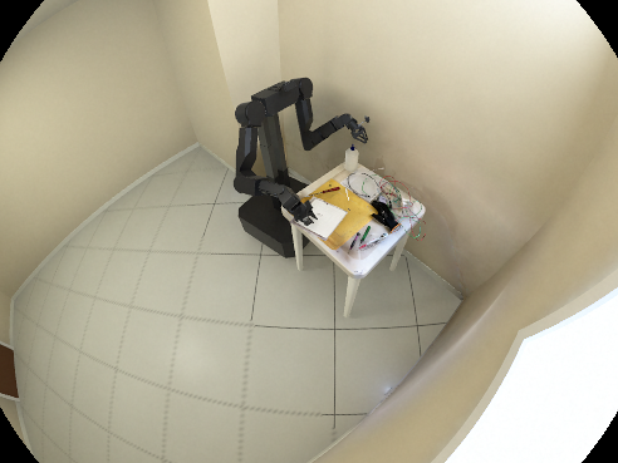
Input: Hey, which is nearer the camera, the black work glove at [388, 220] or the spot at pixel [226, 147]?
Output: the black work glove at [388, 220]
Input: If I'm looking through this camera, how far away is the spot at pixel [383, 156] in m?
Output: 1.47 metres
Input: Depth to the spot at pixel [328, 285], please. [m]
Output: 1.80 metres
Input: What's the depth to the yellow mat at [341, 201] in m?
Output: 1.32 metres
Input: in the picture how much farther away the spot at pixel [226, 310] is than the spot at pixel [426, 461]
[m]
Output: 1.36 metres
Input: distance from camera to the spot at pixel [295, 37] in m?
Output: 1.30 metres
